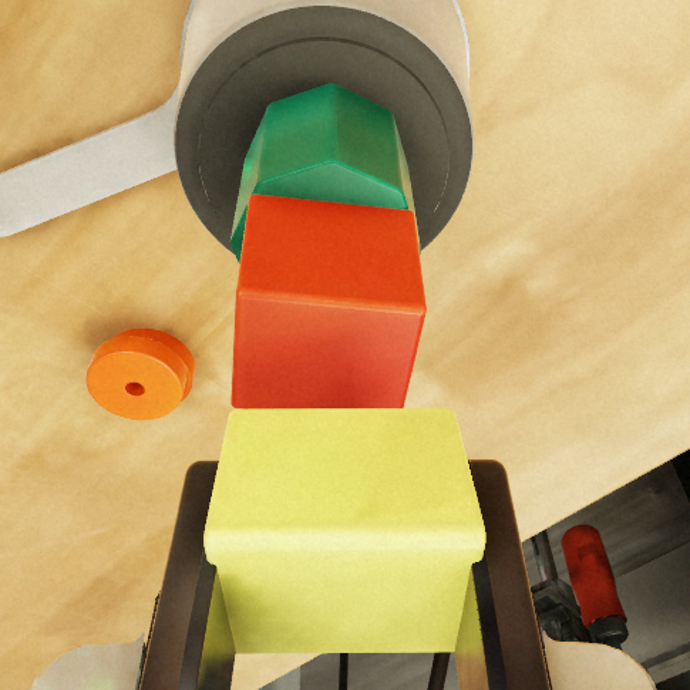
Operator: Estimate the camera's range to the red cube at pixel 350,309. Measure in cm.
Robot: Around 12.8 cm
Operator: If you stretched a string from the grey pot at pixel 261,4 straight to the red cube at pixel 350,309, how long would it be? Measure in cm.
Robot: Around 8.5 cm
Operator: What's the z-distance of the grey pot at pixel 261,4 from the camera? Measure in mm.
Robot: Around 174 mm
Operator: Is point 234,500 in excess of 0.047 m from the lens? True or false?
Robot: True
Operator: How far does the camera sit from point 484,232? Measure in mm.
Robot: Around 271 mm
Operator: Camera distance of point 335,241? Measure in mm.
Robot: Around 141 mm
